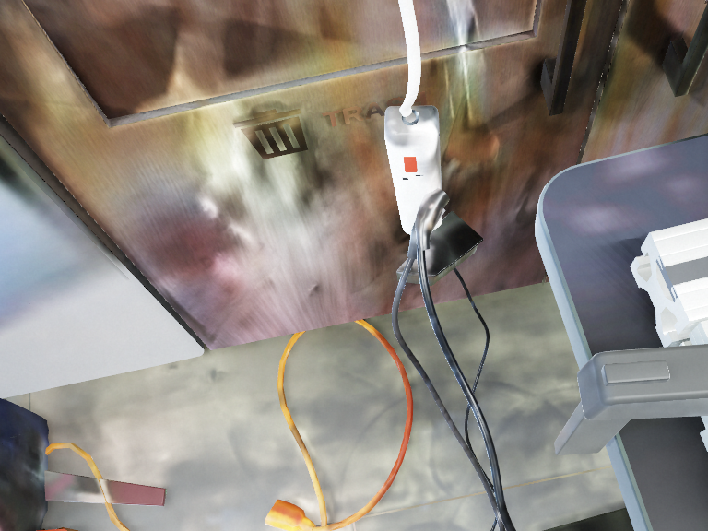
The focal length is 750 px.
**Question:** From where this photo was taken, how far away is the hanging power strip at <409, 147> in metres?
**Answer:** Roughly 0.569 m.

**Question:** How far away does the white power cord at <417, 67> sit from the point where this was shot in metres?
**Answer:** Roughly 0.502 m.

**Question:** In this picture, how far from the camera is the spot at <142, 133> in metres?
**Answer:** Roughly 0.599 m.

